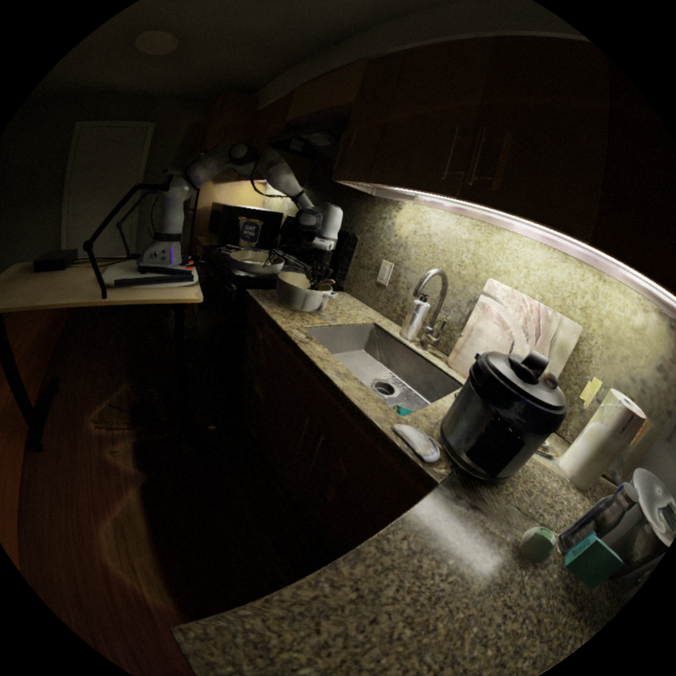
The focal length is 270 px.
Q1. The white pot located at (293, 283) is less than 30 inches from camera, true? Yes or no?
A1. no

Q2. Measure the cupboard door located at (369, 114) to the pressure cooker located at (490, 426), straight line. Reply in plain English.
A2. I'd say 49.9 inches.

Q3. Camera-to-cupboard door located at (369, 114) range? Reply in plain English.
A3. It's about 36.0 inches away.

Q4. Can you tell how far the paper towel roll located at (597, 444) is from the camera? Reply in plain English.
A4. The paper towel roll located at (597, 444) sits about 18.0 inches away.

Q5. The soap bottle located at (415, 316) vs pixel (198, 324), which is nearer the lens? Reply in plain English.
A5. The soap bottle located at (415, 316), by the look of it.

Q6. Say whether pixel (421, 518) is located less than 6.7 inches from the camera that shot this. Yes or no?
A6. no

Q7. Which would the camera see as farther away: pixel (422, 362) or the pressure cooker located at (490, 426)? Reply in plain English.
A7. Pixel (422, 362), I'd say.

